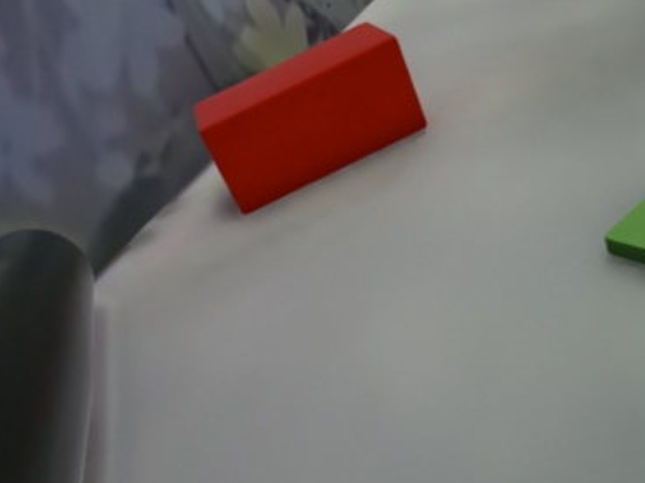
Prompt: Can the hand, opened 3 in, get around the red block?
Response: Yes.

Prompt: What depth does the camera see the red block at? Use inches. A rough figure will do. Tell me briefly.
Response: Maybe 8 in.

